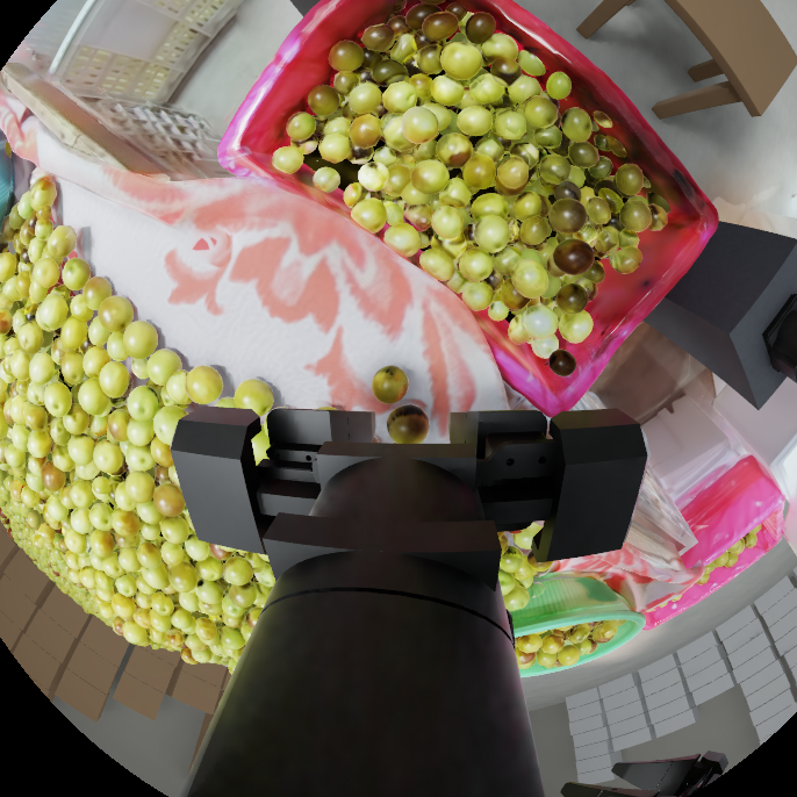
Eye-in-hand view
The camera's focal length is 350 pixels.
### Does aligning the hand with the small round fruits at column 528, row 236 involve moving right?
Yes.

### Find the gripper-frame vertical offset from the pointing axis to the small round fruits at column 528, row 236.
Go 12.5 cm up.

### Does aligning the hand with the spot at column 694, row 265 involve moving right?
Yes.

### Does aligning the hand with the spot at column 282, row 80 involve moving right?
No.

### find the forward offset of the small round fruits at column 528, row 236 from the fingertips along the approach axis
11.1 cm more.

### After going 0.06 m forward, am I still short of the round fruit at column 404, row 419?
No.

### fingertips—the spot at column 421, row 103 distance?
I'd put it at 27.8 cm.

